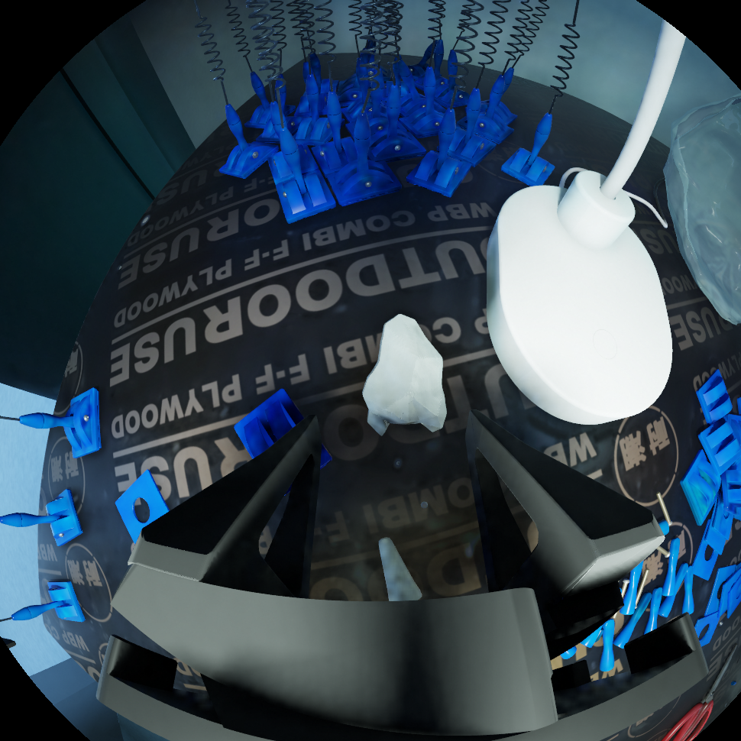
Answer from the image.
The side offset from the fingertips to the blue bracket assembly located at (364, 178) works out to 1.5 cm left.
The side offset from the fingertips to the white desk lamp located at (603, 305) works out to 11.4 cm right.
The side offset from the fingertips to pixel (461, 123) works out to 6.6 cm right.
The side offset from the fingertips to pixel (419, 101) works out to 3.0 cm right.
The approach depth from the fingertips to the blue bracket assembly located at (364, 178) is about 13.3 cm.
